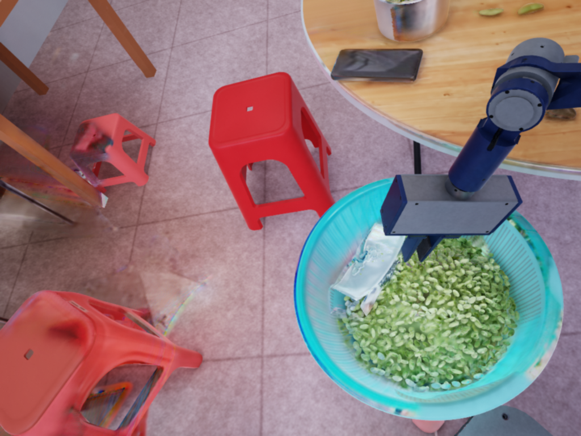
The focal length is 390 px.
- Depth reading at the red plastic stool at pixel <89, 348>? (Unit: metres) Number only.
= 0.966
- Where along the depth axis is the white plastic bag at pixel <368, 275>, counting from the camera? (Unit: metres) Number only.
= 0.797
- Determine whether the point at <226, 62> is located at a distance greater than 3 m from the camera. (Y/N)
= N
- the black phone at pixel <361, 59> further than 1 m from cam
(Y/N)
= N
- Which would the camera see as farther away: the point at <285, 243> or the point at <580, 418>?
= point at <285, 243>
